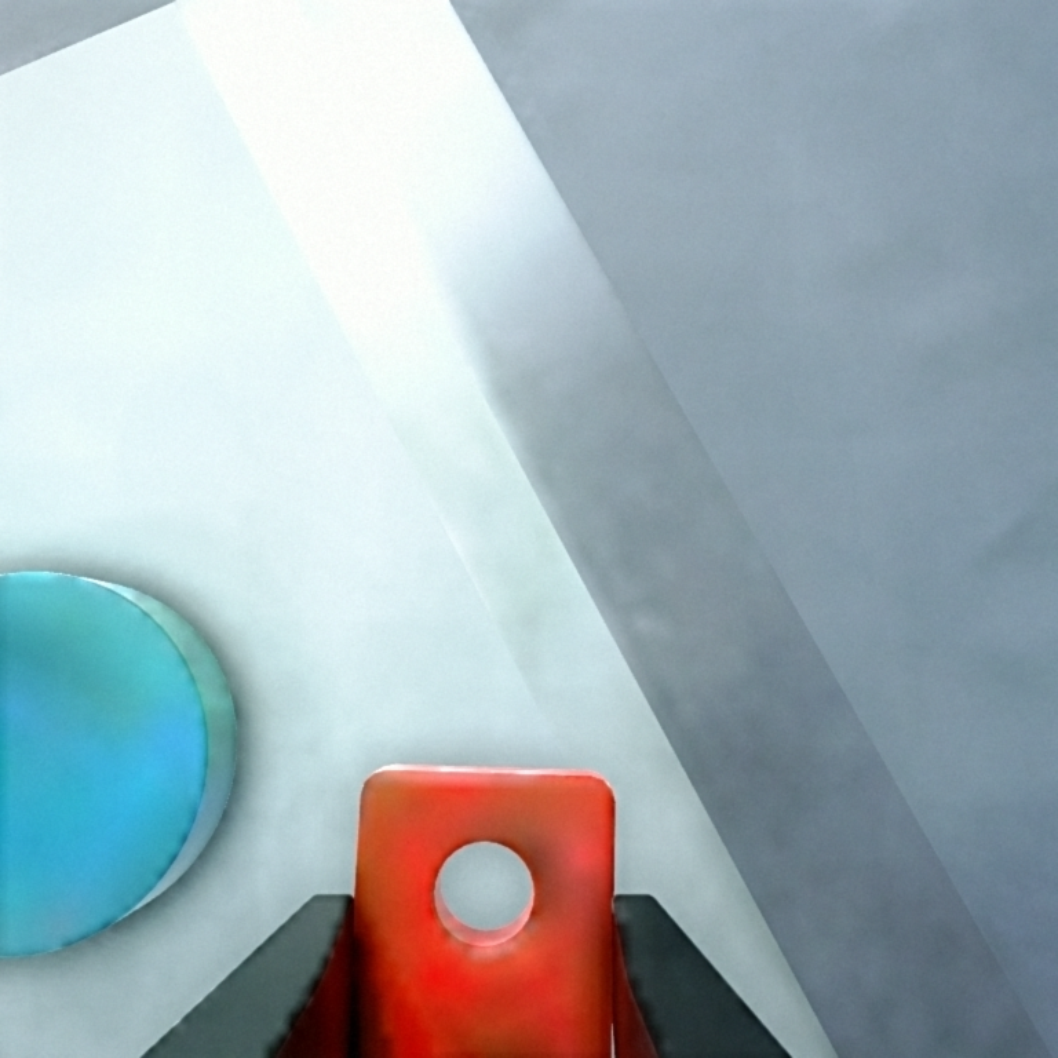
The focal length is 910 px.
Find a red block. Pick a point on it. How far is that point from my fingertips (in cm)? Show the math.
Where the fingertips would meet: at (464, 937), depth ≈ 9.3 cm
Red block: at (565, 831), depth ≈ 9.1 cm
Forward = object depth - fingertip depth = 9.1 - 9.3 = -0.2 cm
Right of the fingertips ≈ 1.0 cm
Down from the fingertips ≈ -1.2 cm
Straight-line distance = √(forward² + right² + down²) = √((-0.2)² + 1.0² + (-1.2)²) = 1.6 cm
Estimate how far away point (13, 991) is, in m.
0.133
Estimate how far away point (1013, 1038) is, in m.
0.133
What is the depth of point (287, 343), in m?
0.148
